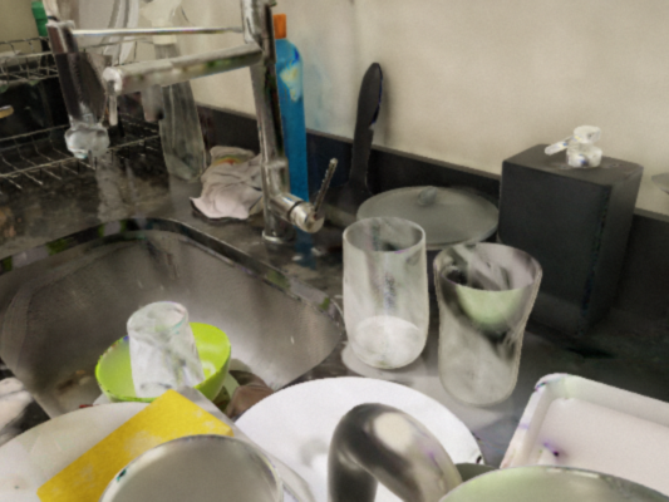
The distance from the camera to the surface at <329, 340> is 66.7 cm.
The chrome tap at <137, 75> is at a depth of 53.1 cm.
The picture puts the drinking glass at <378, 279> at a depth of 46.3 cm.
